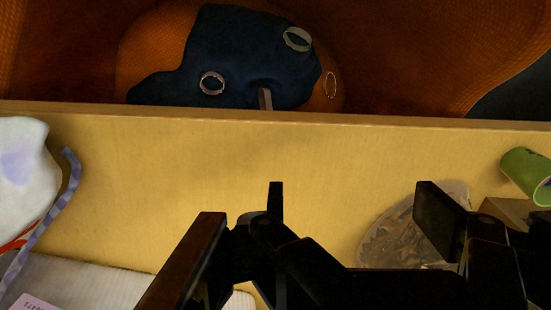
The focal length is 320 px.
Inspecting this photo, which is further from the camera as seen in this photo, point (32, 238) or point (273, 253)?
point (32, 238)

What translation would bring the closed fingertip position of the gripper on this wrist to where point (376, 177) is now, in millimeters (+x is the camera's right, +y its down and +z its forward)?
(76, 5, 186)

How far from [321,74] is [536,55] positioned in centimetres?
34.5

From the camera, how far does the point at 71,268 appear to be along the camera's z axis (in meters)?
0.362

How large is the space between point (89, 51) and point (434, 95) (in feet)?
1.721

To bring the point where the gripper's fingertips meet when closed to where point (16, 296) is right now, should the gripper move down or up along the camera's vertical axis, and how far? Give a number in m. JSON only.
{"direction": "down", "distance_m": 0.121}

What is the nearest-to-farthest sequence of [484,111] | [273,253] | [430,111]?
[273,253], [430,111], [484,111]

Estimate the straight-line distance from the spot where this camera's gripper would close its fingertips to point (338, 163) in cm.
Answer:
17.4

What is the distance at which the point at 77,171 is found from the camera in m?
0.312

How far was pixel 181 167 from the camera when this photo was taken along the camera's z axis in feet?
1.068

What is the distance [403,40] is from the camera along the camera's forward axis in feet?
1.423

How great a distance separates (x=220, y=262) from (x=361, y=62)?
20.06 inches

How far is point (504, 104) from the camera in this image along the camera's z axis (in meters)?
1.174

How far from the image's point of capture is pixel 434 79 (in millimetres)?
421

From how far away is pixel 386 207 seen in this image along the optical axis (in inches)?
14.93

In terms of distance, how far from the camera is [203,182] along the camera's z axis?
0.337m

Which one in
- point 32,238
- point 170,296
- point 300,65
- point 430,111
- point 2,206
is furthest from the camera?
point 300,65

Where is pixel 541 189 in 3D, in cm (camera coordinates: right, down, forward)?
(28.3, 3.6, 33.7)

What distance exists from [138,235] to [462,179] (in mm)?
382

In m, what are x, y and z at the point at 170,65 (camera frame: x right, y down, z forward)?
(-0.187, -0.158, 0.561)

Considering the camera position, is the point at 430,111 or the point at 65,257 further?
the point at 430,111

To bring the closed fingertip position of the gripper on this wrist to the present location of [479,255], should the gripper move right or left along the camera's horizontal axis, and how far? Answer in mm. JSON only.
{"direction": "right", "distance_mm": 20}

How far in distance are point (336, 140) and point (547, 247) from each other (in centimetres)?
22.7

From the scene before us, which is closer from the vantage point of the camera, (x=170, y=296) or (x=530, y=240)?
(x=170, y=296)

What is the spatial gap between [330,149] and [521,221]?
228mm

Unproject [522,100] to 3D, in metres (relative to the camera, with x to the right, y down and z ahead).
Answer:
(0.913, -0.202, 1.171)

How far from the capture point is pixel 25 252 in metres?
0.338
